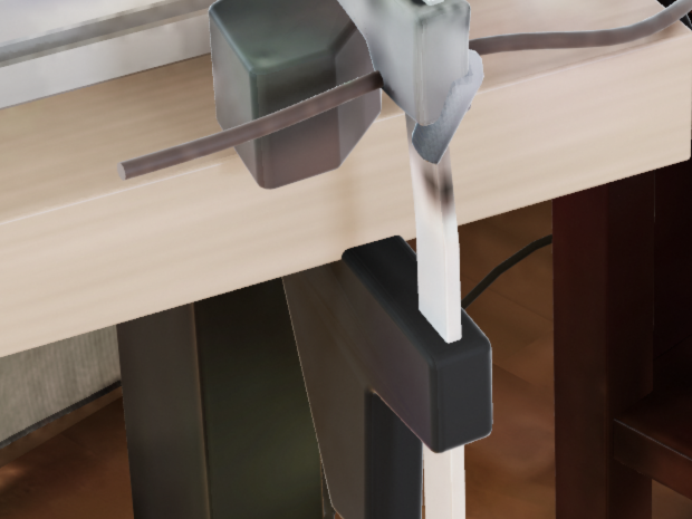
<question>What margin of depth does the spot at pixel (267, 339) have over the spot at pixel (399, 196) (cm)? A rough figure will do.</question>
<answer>35 centimeters</answer>
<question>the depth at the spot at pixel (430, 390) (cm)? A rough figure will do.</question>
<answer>95 centimeters</answer>
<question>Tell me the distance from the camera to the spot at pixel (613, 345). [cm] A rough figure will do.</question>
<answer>177 centimeters</answer>
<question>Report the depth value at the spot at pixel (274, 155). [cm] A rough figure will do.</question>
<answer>92 centimeters</answer>
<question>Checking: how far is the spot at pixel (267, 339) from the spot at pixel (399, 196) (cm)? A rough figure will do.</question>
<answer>35 centimeters</answer>
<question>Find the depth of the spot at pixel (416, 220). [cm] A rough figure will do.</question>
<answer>94 centimeters</answer>
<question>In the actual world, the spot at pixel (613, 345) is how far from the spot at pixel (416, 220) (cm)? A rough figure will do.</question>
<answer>84 centimeters</answer>
